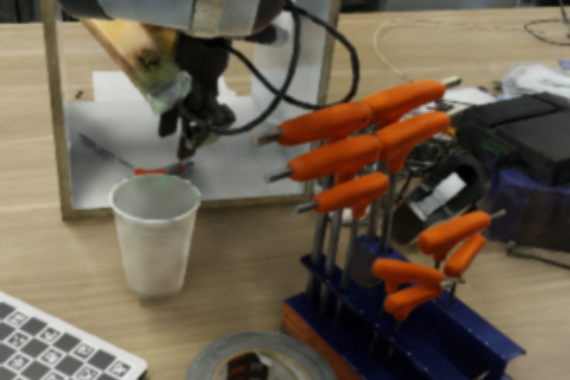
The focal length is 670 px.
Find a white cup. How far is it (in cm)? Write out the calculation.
Position in the image: (155, 211)
Edges: (155, 174), (155, 300)
Apparent size = 300 - 174 = 126 px
Physical size ≈ 13.0 cm
Depth = focal length · physical size / apparent size = 670 · 13.0 / 126 = 69.1 cm
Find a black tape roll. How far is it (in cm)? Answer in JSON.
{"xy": [247, 363], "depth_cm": 58.6}
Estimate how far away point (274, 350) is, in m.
0.582
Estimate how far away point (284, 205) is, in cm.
86.2
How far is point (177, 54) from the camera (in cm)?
62.9
